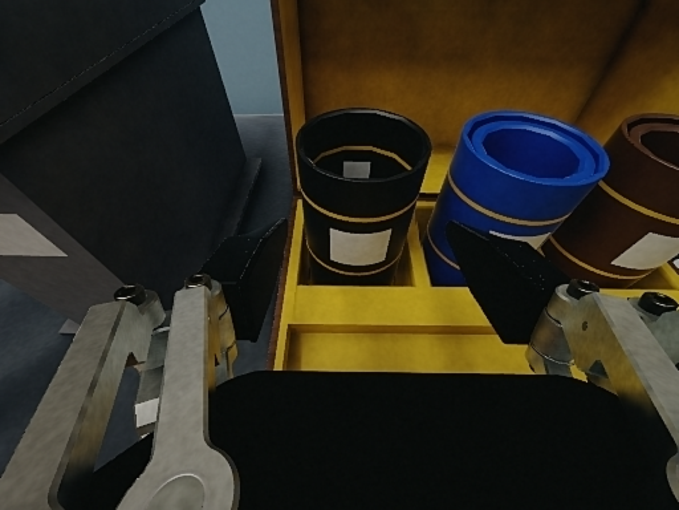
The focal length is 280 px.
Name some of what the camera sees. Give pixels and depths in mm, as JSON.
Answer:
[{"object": "black container", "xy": [371, 179], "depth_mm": 115}]

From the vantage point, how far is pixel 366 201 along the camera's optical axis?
0.401ft

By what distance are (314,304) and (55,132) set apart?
13.3 centimetres

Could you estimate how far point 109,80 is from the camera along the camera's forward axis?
0.443ft

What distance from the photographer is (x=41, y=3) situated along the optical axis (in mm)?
101

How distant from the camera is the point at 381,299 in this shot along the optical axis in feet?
0.538

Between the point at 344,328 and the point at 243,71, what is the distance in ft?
1.725

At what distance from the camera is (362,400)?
4.1 cm

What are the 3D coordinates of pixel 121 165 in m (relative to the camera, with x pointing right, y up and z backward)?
(-0.110, 0.045, -0.143)

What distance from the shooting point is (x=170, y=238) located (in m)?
0.183

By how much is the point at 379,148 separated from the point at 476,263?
3.82 inches

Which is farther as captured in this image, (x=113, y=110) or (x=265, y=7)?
(x=265, y=7)

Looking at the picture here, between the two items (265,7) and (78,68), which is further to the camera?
(265,7)

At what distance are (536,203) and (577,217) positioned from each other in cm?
6.9

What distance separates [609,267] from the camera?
165 millimetres

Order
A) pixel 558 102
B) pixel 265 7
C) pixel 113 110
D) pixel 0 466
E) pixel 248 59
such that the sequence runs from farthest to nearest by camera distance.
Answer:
pixel 248 59 → pixel 265 7 → pixel 558 102 → pixel 0 466 → pixel 113 110

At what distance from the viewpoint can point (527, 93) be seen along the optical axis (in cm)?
24.1

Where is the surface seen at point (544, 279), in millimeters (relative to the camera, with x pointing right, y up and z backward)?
(53, -6, -74)
